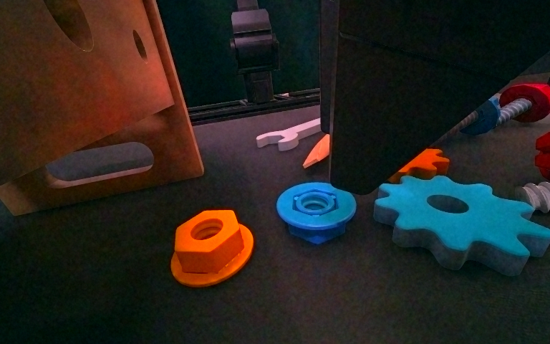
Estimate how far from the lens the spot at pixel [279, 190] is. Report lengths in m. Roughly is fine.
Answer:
I'd estimate 0.13 metres.
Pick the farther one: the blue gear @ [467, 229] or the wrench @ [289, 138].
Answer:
I think the wrench.
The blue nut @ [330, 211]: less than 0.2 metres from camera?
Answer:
yes
